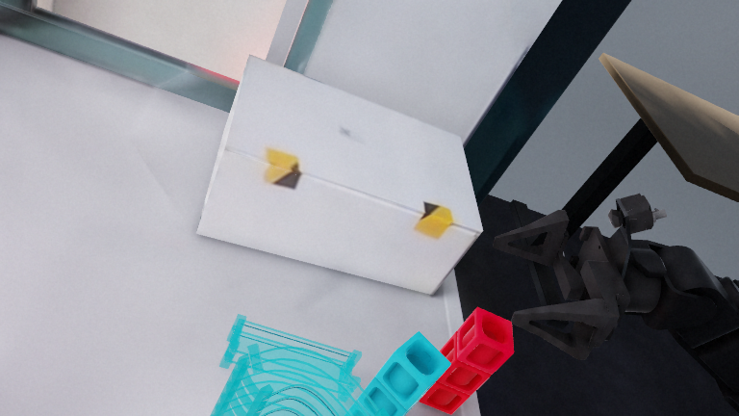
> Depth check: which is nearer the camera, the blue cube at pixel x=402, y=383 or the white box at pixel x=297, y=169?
The blue cube.
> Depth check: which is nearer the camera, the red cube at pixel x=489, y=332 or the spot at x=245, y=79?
The red cube at pixel x=489, y=332.
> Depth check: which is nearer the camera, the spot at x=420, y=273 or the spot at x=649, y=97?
The spot at x=420, y=273.
